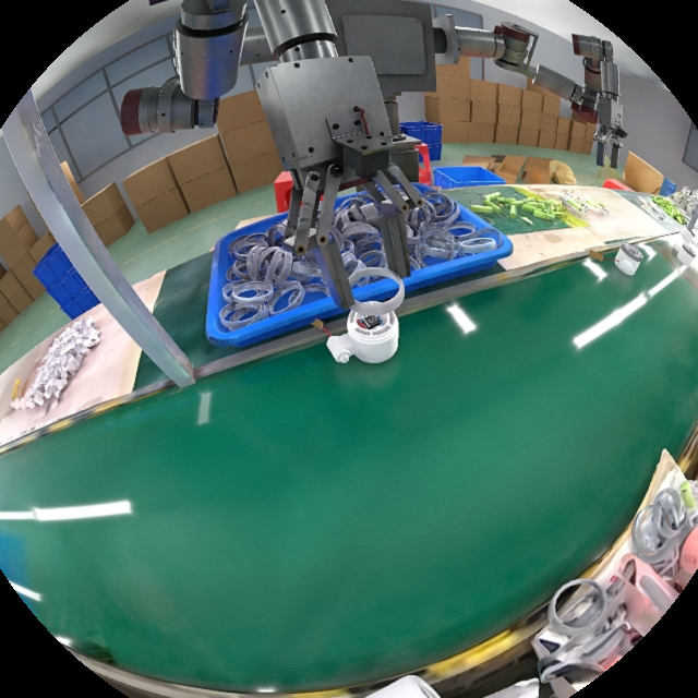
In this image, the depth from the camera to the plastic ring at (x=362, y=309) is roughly 25 cm.
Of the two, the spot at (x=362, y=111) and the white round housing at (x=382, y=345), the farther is the white round housing at (x=382, y=345).
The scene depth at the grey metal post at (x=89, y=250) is 17 cm.
